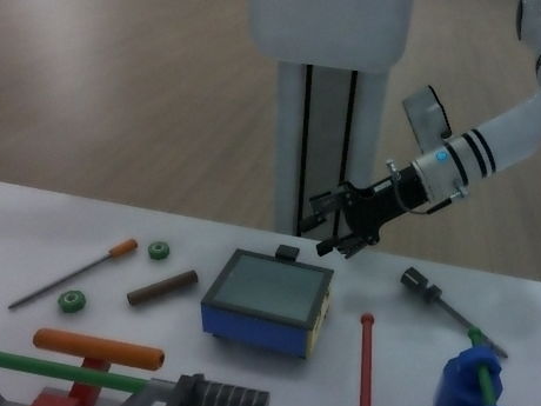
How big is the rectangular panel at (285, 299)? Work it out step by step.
True size: about 13.5 cm
Edge pixels: (214, 282), (328, 310)
Apparent size = sqrt((328 - 214)^2 + (310 - 282)^2) = 117 px
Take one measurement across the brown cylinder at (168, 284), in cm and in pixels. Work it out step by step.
True size: about 8.6 cm
Edge pixels: (128, 300), (197, 274)
Apparent size = sqrt((197 - 128)^2 + (300 - 274)^2) = 74 px
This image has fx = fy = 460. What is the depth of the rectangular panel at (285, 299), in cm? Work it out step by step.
Distance from the camera = focal length * true size / apparent size = 460 * 13.5 / 117 = 53.1 cm
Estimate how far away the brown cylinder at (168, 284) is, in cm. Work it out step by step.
Distance from the camera = focal length * true size / apparent size = 460 * 8.6 / 74 = 53.5 cm
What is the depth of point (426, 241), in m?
2.034
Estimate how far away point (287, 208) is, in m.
0.940
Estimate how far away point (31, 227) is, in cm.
65.9
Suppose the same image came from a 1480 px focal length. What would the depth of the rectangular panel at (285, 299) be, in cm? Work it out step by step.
Distance from the camera = focal length * true size / apparent size = 1480 * 13.5 / 117 = 170.8 cm
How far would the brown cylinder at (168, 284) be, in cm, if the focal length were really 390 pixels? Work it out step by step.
Distance from the camera = focal length * true size / apparent size = 390 * 8.6 / 74 = 45.3 cm
